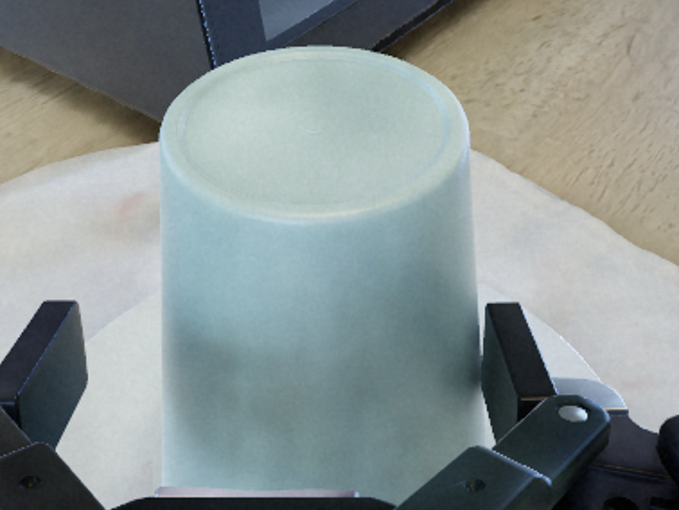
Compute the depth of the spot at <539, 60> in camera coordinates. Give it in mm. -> I'd say 433 millimetres.
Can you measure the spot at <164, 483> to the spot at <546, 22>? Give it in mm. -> Close to 345 millimetres.
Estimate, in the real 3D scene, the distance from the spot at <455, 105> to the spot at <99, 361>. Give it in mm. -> roughly 155 millimetres
